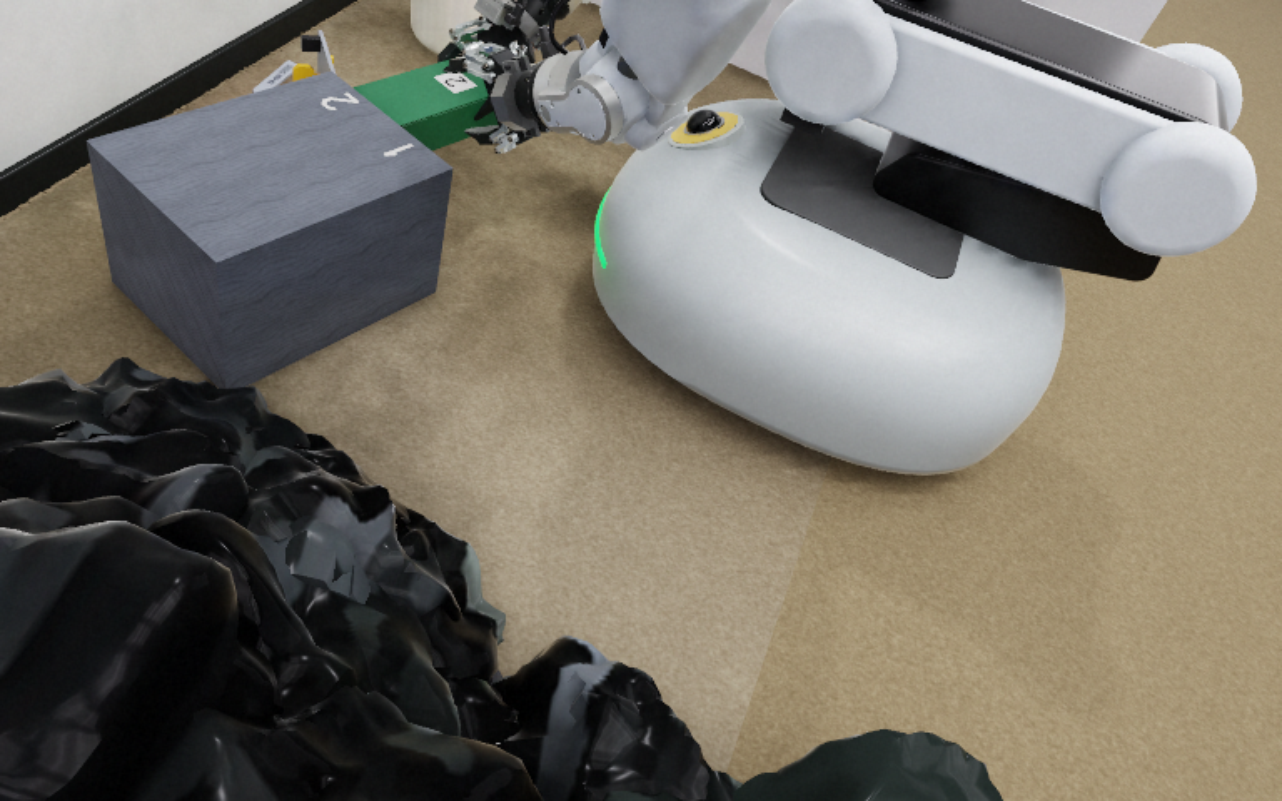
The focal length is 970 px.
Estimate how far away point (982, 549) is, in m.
1.19
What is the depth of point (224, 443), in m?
0.89
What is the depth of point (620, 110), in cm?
82.6
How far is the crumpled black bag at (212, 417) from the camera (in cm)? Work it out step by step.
Actual size ~ 21.9 cm
Edges: (90, 382), (310, 445)
Apparent size = sqrt((310 - 90)**2 + (445 - 382)**2) = 229 px
Distance = focal length * actual size / apparent size = 970 * 21.9 / 229 = 92.8 cm
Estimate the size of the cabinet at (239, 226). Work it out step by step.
Actual size ~ 37.0 cm
Edges: (118, 287), (416, 138)
Apparent size = sqrt((416 - 118)**2 + (287 - 138)**2) = 333 px
